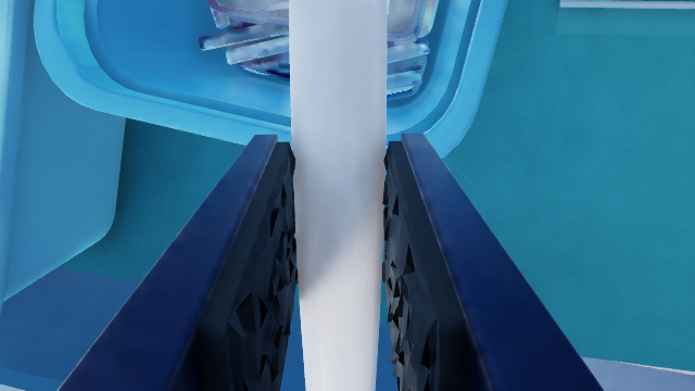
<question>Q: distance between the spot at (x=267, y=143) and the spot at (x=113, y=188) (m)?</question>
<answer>Just about 0.266 m.</answer>
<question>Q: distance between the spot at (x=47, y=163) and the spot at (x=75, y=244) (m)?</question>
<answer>Just about 0.057 m.</answer>
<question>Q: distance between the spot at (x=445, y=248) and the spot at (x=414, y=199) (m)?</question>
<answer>Just about 0.014 m.</answer>
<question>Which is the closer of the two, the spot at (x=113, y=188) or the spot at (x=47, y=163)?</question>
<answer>The spot at (x=47, y=163).</answer>
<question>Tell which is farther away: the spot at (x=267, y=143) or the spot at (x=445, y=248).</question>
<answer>The spot at (x=267, y=143), by depth.</answer>
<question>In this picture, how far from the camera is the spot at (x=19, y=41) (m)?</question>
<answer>About 0.202 m.</answer>
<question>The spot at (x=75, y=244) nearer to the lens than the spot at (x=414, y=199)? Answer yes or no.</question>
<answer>No.</answer>
